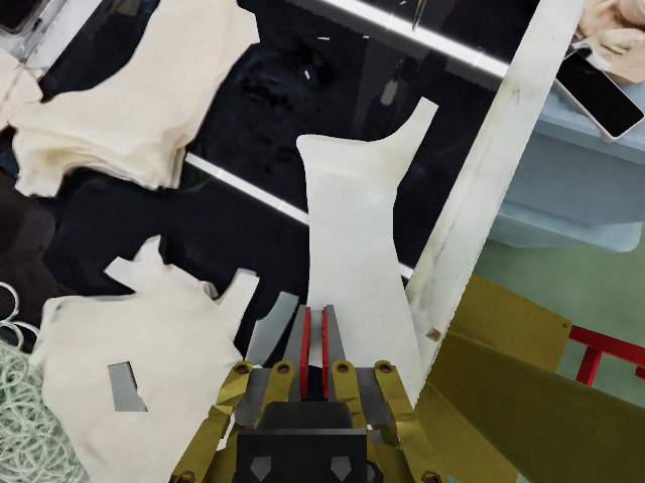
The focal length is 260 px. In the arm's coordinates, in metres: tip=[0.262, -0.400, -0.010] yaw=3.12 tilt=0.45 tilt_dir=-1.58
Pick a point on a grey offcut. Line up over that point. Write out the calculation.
Grey offcut: pixel (259, 347)
Spot straight below the gripper: (317, 314)
Offset right in the picture ≈ -0.048 m
Offset up in the picture ≈ -0.027 m
Picture right, in the arm's axes = (cos(yaw), sin(yaw)) = (cos(3.12), sin(3.12)) = (-1.000, 0.022)
Picture up, in the arm's axes = (-sin(yaw), cos(yaw)) = (-0.022, -1.000)
Move = offset right × picture right + offset up × picture up = -0.048 × (-1.000, 0.022) + (-0.027) × (-0.022, -1.000) = (0.049, 0.026) m
Goal = tip + move = (0.262, -0.400) + (0.049, 0.026) = (0.311, -0.374) m
Distance to move = √(0.049² + 0.026²) = 0.055 m
Lined up before moving (within 0.02 m)? 0.055 ≥ 0.02, so no
